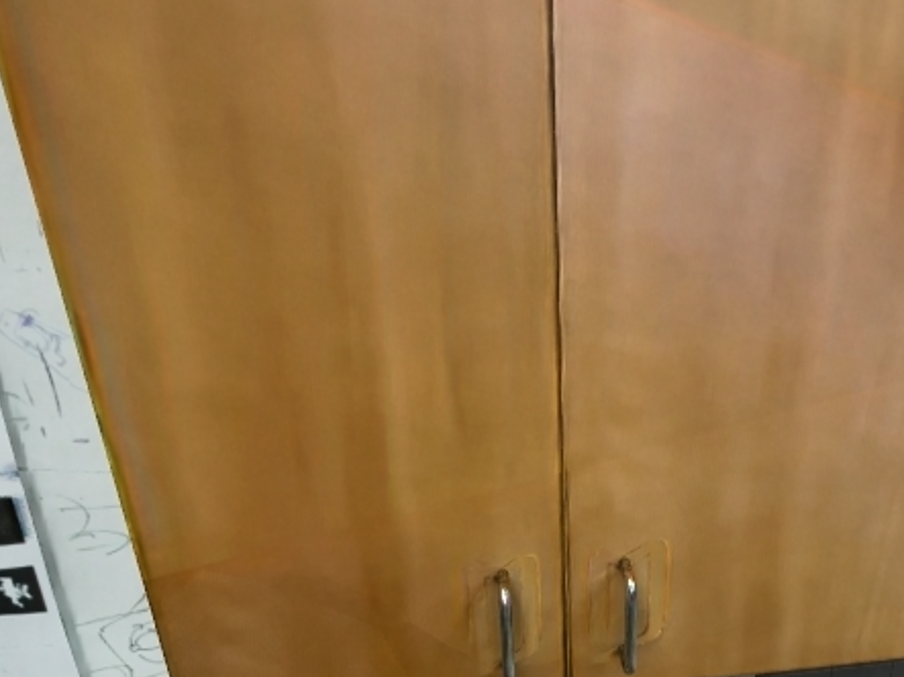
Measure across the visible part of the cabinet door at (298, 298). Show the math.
Real size ~ 34.2 cm
Edge pixels: (65, 304), (556, 292)
Size in the image = sqrt((556 - 65)**2 + (304 - 292)**2) = 491 px
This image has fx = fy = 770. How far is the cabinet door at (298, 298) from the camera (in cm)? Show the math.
Distance = focal length * real size / size in the image = 770 * 34.2 / 491 = 53.6 cm
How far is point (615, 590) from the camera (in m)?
0.69
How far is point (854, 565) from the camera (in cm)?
70.9
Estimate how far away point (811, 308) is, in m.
0.60
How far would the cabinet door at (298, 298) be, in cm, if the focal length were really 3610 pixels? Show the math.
Distance = focal length * real size / size in the image = 3610 * 34.2 / 491 = 251.5 cm
